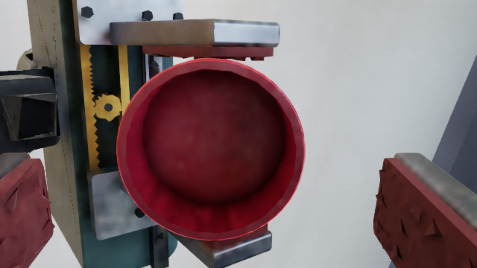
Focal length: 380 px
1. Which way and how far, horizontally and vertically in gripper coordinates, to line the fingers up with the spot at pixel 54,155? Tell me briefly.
The gripper should go 7.9 cm left and 3.2 cm down.
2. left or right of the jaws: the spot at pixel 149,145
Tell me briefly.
The answer is left.
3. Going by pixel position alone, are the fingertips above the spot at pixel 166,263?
Yes.
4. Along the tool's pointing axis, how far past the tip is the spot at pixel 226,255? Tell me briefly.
Close to 0.8 cm.
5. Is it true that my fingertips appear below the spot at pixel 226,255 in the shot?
No.
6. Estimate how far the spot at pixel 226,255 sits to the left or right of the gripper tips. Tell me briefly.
Roughly 0.2 cm right for the spot at pixel 226,255.
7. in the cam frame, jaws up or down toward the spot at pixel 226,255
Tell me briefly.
Go down.
